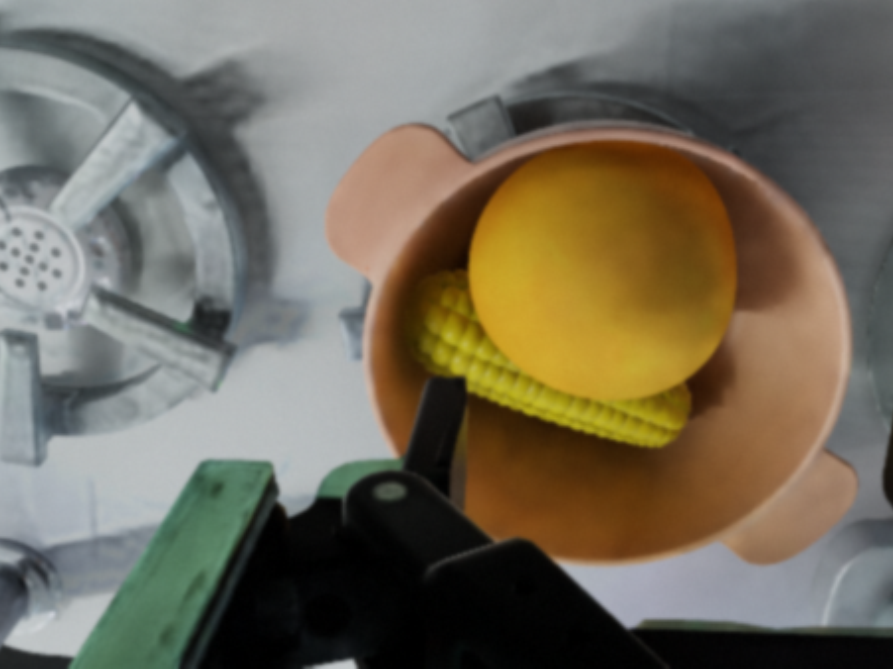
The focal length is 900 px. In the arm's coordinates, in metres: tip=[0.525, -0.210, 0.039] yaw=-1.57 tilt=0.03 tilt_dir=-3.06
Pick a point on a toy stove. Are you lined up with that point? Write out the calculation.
Toy stove: at (14, 238)
Spot straight below the gripper: (648, 333)
Offset right in the image: about -0.188 m
Offset up in the image: about -0.010 m (as if seen from straight overhead; perspective puts the point's pixel above the landing spot)
Image right, in the arm's axes = (cos(yaw), sin(yaw)) = (cos(-1.57), sin(-1.57)) = (0.001, -1.000)
Image up, in the arm's axes = (-sin(yaw), cos(yaw)) = (1.000, 0.001)
Move = offset right * image right + offset up * image up = -0.188 * (0.001, -1.000) + (-0.010) * (1.000, 0.001) = (-0.010, 0.188) m
Target = tip + move = (0.525, -0.210) + (-0.010, 0.188) = (0.515, -0.022) m
Length of the move = sqrt((-0.010)^2 + 0.188^2) = 0.188 m
Lined up (within 0.02 m)? 0.188 >= 0.02, so no
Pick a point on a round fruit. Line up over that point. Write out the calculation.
Round fruit: at (598, 254)
Spot straight below the gripper: (648, 333)
Offset right in the image: about -0.012 m
Offset up in the image: about 0.018 m
Image right, in the arm's axes = (cos(yaw), sin(yaw)) = (cos(-1.57), sin(-1.57)) = (0.001, -1.000)
Image up, in the arm's axes = (-sin(yaw), cos(yaw)) = (1.000, 0.001)
Move = offset right * image right + offset up * image up = -0.012 * (0.001, -1.000) + 0.018 * (1.000, 0.001) = (0.018, 0.012) m
Target = tip + move = (0.525, -0.210) + (0.018, 0.012) = (0.543, -0.198) m
Length of the move = sqrt(0.018^2 + 0.012^2) = 0.022 m
Lined up already (within 0.02 m)? 0.022 >= 0.02, so no
